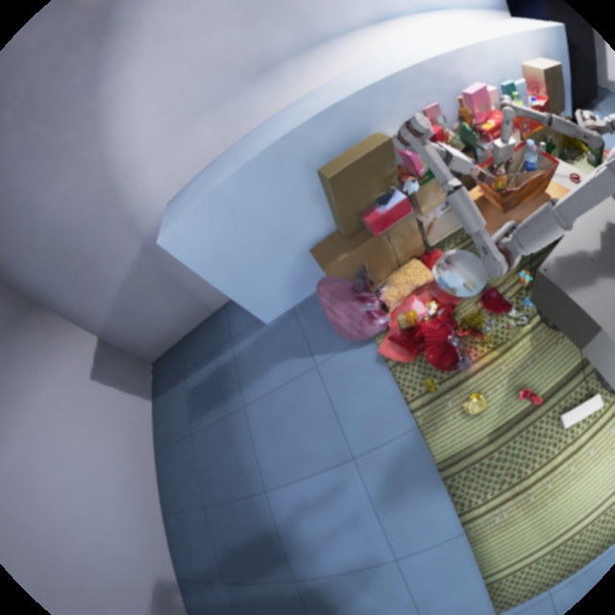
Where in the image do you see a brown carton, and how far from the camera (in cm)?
[331,259], 119.6 cm

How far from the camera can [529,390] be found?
769 mm

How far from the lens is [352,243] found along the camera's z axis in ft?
3.863

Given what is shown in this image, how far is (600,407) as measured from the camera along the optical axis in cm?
55.8

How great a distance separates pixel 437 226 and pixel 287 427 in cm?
125.4

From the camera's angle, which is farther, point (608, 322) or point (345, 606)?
point (345, 606)

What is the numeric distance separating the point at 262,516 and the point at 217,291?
1483 mm

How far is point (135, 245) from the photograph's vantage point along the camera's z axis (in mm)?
1438

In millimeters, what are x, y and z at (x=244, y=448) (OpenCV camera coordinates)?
(-340, 761, 1332)

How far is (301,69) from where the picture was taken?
1.027 meters

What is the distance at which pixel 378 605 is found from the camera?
618 mm

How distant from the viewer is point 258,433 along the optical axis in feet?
4.377

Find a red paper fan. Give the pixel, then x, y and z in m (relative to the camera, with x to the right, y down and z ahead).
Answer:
[435,338], at (0.535, 0.130, 1.061)

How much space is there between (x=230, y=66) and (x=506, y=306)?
5.471 feet

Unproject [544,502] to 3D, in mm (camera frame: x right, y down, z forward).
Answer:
(856, 703, 548)

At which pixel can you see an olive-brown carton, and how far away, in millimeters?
(345,180), 950 millimeters

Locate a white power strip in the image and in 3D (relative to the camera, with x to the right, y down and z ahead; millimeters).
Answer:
(598,402), at (1087, 354, 570)

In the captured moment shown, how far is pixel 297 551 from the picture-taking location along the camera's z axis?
0.912 metres

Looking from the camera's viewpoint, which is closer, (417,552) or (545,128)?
(417,552)

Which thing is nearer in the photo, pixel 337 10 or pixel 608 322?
pixel 608 322

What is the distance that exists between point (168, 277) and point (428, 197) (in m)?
1.619
